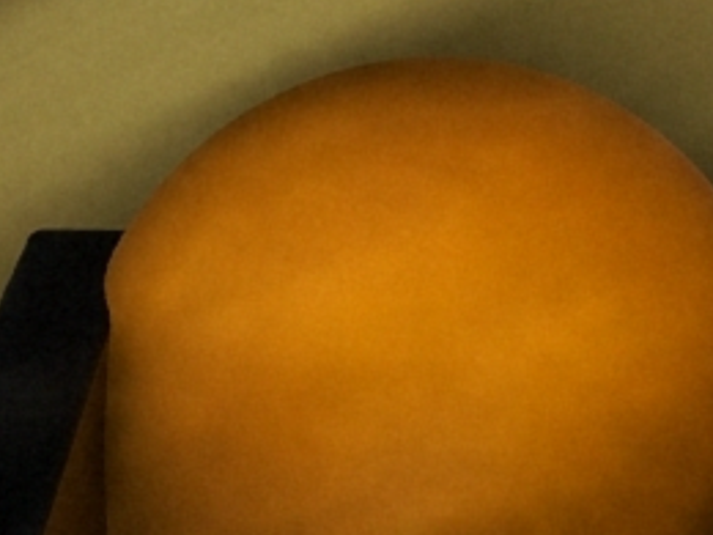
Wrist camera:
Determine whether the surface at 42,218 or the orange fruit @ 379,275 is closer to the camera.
Measured from the camera, the closer of the surface at 42,218 and the orange fruit @ 379,275 is the orange fruit @ 379,275.
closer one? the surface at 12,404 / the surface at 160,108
The surface at 12,404 and the surface at 160,108 differ in depth, and the closer of them is the surface at 12,404.
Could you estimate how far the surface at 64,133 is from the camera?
The surface at 64,133 appears at a camera distance of 16.4 cm.
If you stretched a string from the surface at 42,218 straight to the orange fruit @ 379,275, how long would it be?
The distance from the surface at 42,218 to the orange fruit @ 379,275 is 7.4 cm.
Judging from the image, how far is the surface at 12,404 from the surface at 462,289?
distance from the surface at 12,404 to the surface at 462,289 is roughly 2.3 cm
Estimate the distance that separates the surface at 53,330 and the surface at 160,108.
A string stretched from the surface at 53,330 to the surface at 160,108 would measure 6.2 cm.
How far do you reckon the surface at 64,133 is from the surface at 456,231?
The direct distance between the surface at 64,133 and the surface at 456,231 works out to 7.5 cm.
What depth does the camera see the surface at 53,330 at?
In this image, the depth of the surface at 53,330 is roughly 10.2 cm.
